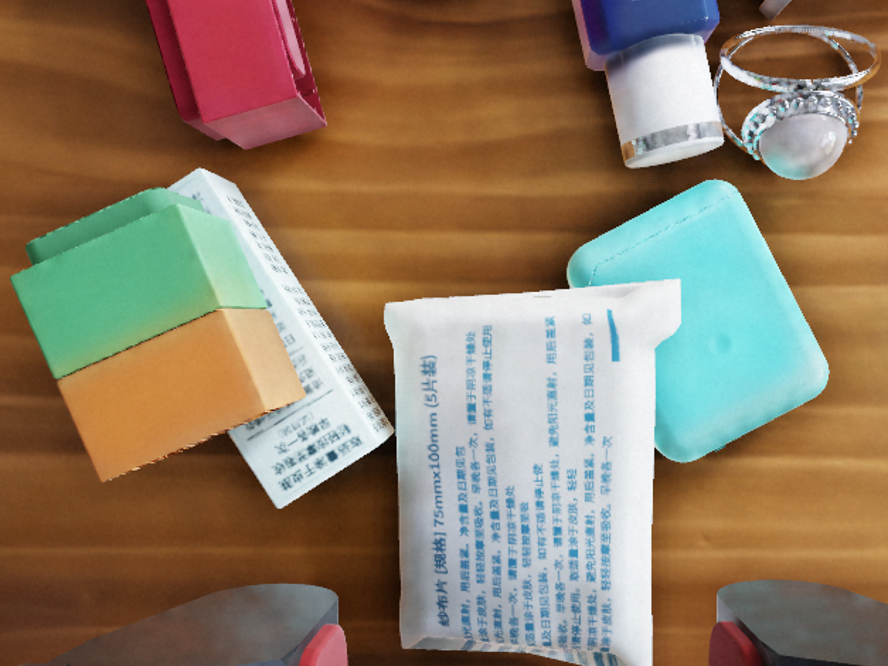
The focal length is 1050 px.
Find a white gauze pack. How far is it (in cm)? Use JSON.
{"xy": [490, 506], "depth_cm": 21.1}
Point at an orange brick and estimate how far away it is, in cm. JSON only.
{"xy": [142, 424], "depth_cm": 17.9}
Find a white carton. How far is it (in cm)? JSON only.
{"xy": [340, 410], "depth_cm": 21.0}
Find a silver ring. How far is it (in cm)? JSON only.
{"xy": [830, 121], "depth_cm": 21.0}
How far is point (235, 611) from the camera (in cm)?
18.2
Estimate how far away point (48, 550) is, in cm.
23.7
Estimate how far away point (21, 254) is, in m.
0.235
